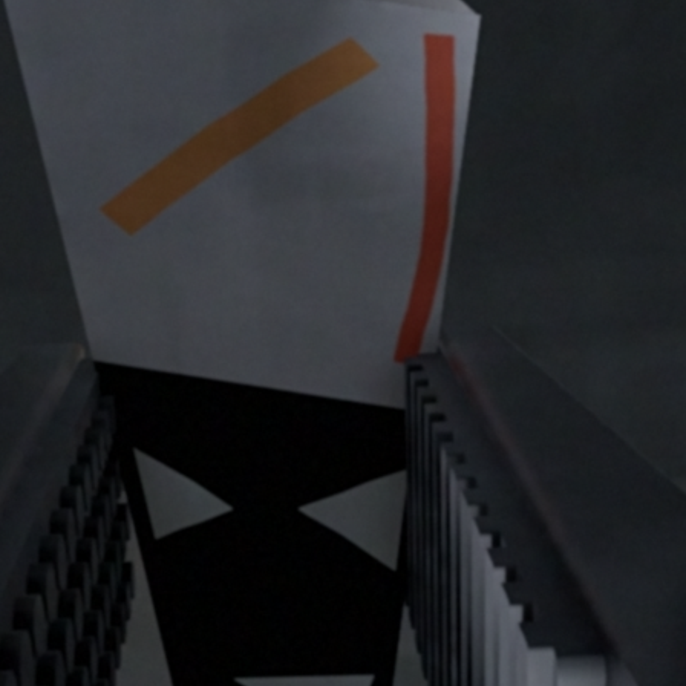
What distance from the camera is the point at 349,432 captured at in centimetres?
10.3

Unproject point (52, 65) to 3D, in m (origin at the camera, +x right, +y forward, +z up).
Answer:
(-0.021, 0.095, 0.020)

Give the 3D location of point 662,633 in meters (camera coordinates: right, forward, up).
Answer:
(0.013, 0.054, -0.012)

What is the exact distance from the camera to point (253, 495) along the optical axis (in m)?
0.104

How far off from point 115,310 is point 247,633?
2.8cm

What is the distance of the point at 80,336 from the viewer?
10.34 inches

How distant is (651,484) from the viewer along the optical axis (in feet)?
0.233

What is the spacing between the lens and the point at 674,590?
0.058 meters

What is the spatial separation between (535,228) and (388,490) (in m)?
0.167

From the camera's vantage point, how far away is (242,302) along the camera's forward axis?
3.94 inches

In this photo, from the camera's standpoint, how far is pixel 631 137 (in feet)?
0.862

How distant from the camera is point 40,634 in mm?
65
